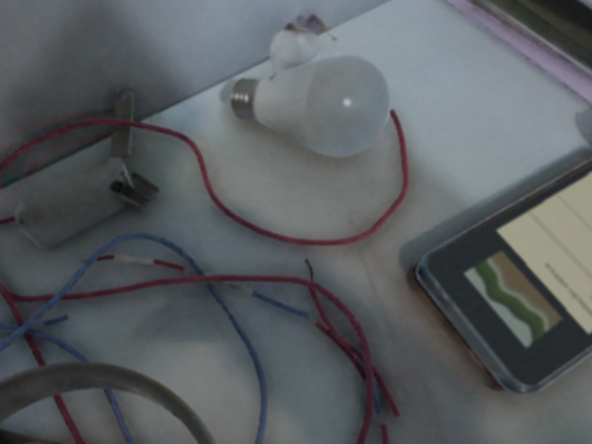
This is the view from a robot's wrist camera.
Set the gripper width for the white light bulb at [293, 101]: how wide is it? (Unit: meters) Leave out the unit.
0.052
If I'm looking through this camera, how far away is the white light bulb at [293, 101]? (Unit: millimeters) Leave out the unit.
241
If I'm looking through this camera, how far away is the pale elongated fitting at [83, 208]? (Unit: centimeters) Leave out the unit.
23.6
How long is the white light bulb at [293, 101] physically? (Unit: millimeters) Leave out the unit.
75
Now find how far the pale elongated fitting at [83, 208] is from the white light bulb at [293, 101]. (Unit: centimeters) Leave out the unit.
13.2
